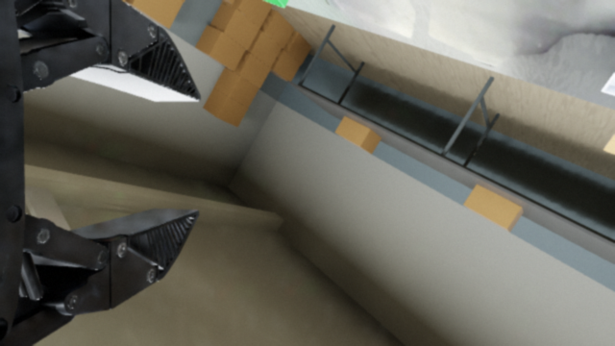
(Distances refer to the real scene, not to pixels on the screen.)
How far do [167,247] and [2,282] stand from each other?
93 millimetres

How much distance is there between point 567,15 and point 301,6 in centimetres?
101.0

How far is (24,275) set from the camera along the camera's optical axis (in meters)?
0.095

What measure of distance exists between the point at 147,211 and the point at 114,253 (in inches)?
2.46

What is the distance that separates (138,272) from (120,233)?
1.8cm

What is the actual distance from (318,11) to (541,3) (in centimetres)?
87.3

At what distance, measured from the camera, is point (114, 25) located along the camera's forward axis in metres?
0.118

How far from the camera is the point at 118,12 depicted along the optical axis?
4.72 inches

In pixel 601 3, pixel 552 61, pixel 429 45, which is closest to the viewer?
pixel 601 3

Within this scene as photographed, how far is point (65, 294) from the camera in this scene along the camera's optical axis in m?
0.101

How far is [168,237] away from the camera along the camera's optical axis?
16.0 cm

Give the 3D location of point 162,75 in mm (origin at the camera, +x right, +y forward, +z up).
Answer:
(-64, 152, 43)

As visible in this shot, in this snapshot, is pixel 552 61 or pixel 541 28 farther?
pixel 552 61

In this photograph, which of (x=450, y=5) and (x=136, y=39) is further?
(x=450, y=5)

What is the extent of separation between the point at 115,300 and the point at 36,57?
0.082m

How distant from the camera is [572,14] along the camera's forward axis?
24.72 inches

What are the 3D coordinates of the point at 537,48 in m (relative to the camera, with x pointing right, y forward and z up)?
(0.522, 0.782, 0.282)

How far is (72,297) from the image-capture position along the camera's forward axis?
0.337 ft

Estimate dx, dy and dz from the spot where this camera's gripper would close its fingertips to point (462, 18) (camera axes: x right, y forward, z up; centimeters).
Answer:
(45.0, 64.3, 36.6)

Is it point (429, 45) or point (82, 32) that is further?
point (429, 45)

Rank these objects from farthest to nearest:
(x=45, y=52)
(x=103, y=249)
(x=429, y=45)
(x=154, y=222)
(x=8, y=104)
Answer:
1. (x=429, y=45)
2. (x=154, y=222)
3. (x=103, y=249)
4. (x=45, y=52)
5. (x=8, y=104)

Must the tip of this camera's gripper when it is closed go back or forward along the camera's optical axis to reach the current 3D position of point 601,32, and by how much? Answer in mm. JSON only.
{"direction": "forward", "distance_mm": 432}

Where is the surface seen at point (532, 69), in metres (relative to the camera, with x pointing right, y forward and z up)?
(0.574, 0.878, 0.263)

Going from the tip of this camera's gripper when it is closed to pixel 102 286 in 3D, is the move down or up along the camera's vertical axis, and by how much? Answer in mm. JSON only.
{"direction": "down", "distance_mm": 48}

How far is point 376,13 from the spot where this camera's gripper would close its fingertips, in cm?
105.6

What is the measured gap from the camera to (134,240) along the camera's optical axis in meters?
0.136

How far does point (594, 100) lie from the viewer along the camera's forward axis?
33.53 inches
